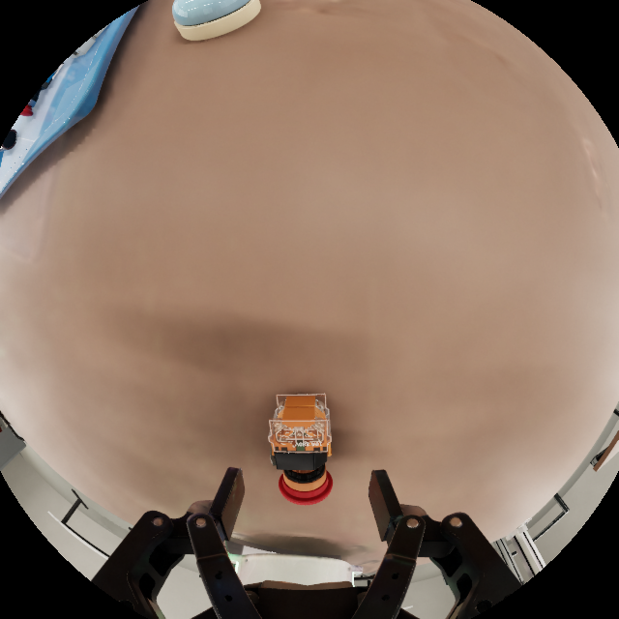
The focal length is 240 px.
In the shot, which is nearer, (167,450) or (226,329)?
(226,329)

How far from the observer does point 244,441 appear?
0.515 ft

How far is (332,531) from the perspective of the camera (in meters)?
0.197

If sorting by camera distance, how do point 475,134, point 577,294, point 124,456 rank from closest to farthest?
point 475,134
point 577,294
point 124,456

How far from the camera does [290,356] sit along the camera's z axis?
138 millimetres

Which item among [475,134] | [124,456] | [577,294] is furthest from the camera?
[124,456]

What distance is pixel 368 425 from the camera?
0.151 meters

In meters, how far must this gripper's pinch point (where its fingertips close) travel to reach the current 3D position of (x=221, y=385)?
0.080

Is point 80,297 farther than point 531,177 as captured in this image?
Yes

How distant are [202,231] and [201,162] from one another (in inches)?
1.67

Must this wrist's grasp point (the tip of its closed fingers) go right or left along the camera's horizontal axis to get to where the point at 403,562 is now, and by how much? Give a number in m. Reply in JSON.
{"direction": "right", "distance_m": 0.031}

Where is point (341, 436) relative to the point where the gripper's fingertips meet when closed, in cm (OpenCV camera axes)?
(2.3, -0.7, 3.8)

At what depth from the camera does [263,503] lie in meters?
0.181

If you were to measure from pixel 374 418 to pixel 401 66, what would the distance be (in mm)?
240

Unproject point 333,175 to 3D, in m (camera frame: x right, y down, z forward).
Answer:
(0.012, -0.071, 0.113)

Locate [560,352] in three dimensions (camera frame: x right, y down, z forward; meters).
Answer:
(0.241, 0.041, 0.137)

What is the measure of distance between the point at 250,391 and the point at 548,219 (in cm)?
25.7

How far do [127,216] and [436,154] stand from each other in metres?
0.197

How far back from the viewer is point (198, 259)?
0.125 metres

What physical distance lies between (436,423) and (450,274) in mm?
112

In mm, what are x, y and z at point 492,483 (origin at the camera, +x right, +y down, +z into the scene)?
(231, 219, 183)

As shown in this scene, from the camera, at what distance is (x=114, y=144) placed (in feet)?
0.339

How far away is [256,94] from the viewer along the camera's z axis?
0.326 feet

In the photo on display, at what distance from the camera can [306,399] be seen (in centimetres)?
13.6

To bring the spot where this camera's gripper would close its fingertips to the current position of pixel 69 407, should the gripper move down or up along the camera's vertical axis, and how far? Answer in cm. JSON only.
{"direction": "down", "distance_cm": 2.0}

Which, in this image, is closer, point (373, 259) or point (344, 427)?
point (373, 259)

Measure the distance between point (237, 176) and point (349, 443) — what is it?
188 millimetres
